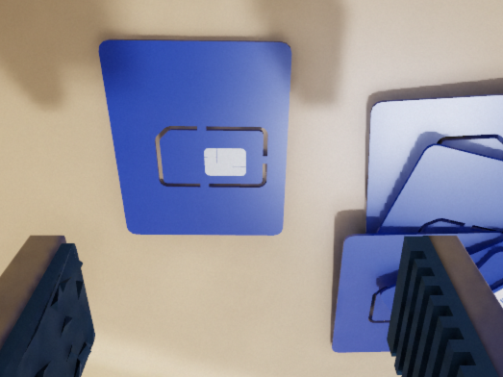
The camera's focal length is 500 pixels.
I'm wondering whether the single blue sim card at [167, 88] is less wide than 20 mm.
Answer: No.
